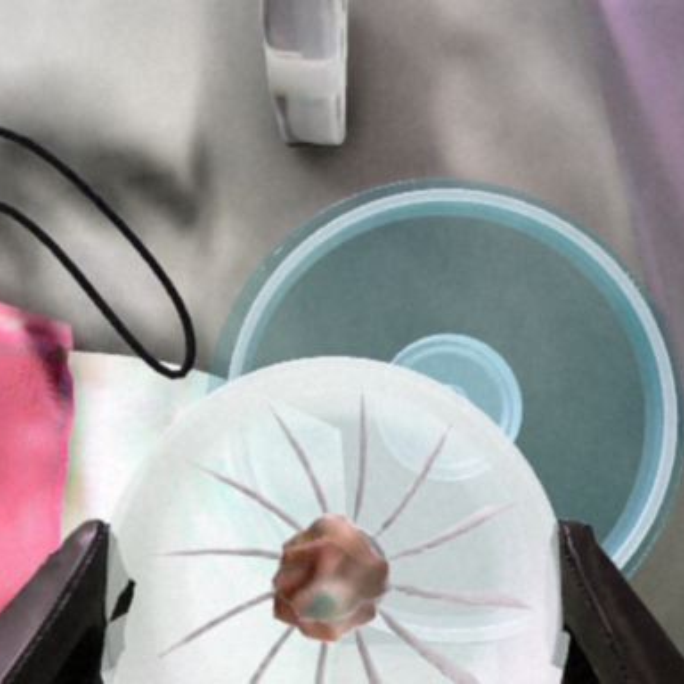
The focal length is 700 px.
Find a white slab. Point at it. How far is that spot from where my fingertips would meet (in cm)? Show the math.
Where the fingertips would meet: pixel (334, 543), depth ≈ 10.9 cm
White slab: pixel (301, 38), depth ≈ 13.3 cm
Ahead = object depth - fingertip depth = 13.3 - 10.9 = 2.4 cm
Right of the fingertips ≈ -0.7 cm
Down from the fingertips ≈ -8.9 cm
Distance = √(ahead² + right² + down²) = √(2.4² + (-0.7)² + (-8.9)²) = 9.2 cm
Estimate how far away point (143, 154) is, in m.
0.18
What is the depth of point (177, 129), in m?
0.19
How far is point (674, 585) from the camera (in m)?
0.17
